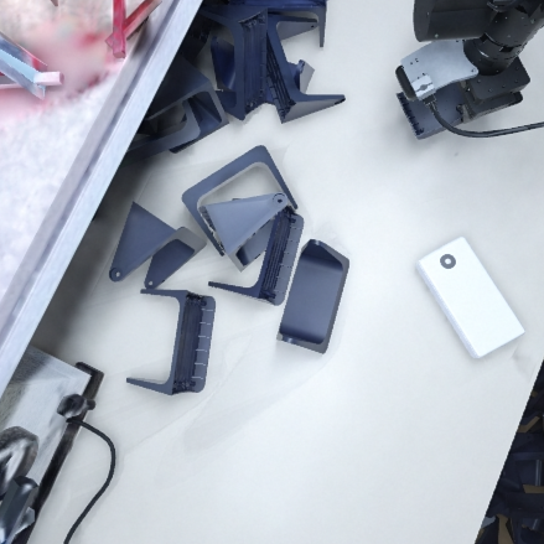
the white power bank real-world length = 15 centimeters
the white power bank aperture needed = 8 centimeters
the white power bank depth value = 68 centimeters
